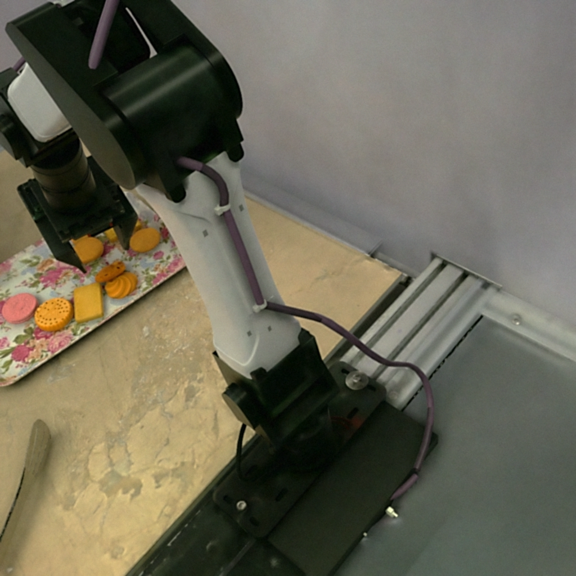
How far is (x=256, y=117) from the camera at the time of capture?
0.92 m

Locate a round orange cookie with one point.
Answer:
(145,237)

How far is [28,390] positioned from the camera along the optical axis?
2.635 feet

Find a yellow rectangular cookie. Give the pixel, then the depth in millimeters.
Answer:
(92, 307), 857 millimeters

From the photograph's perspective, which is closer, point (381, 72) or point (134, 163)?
point (134, 163)

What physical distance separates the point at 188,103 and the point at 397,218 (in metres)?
0.48

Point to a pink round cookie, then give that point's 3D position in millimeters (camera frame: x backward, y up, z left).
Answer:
[17,314], at (-868, -34, 347)

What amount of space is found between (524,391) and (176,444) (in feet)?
1.22

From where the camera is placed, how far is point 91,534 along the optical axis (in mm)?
677

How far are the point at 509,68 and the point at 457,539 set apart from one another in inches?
16.62

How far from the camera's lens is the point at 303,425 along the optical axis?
2.014 feet

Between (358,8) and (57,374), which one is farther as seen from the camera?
(57,374)

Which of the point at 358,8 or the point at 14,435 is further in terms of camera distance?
the point at 14,435

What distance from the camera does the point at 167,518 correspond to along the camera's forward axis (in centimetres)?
67.6

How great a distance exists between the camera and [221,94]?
1.413 feet

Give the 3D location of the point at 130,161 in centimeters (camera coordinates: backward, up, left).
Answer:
(-40.4, 7.6, 9.4)

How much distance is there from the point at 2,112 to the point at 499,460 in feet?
1.88

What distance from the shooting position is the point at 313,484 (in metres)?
0.65

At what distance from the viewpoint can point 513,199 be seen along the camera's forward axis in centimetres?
69.3

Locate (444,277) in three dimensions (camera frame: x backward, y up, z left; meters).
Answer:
(-0.818, 0.013, -0.189)
